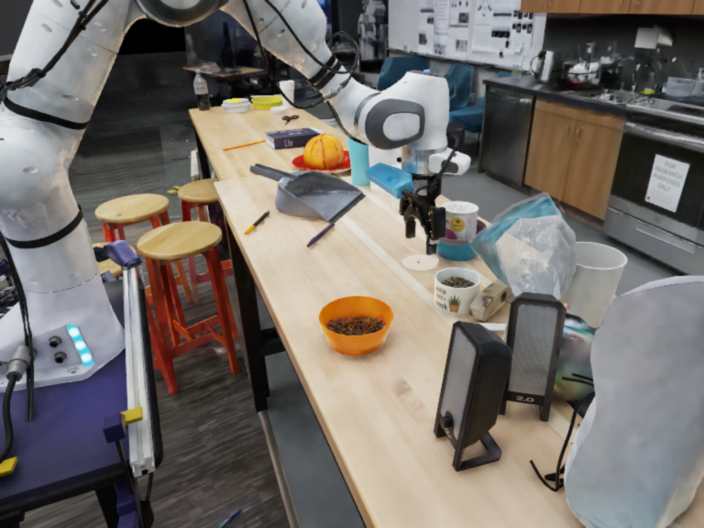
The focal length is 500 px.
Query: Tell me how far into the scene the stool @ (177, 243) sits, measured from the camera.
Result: 2003 millimetres
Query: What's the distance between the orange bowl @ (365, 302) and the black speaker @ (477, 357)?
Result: 355 millimetres
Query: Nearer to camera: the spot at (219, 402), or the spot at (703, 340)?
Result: The spot at (703, 340)
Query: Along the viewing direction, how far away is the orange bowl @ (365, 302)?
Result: 857 millimetres
